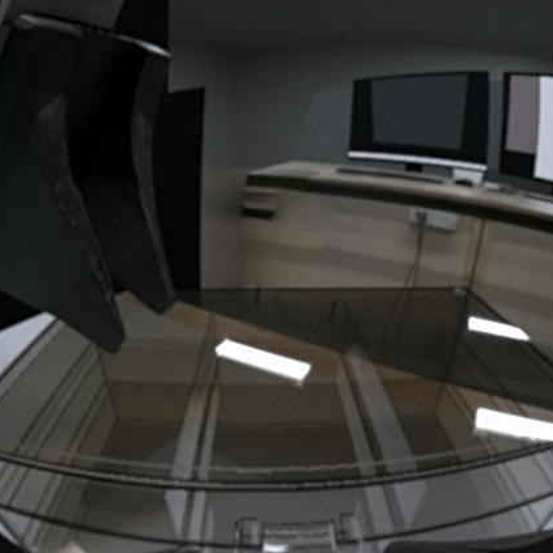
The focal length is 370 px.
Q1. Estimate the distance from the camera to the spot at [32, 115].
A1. 88 mm

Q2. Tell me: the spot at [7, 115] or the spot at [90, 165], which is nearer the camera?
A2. The spot at [7, 115]

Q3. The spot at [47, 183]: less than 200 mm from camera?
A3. Yes

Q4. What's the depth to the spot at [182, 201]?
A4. 1016 mm

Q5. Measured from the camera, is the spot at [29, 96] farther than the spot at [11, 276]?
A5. No

